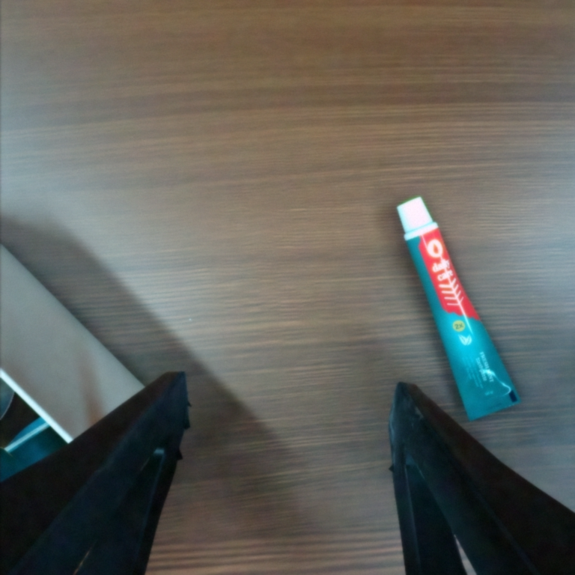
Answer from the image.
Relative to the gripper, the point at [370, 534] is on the right.
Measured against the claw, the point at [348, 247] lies right.
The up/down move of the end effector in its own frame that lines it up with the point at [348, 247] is 0.035 m down.
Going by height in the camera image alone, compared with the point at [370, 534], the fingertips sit higher.
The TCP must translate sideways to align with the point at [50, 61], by 0.150 m left.
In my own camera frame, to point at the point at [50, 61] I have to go up.
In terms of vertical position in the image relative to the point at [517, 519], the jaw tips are further up.
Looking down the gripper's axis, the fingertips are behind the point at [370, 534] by 0.081 m.
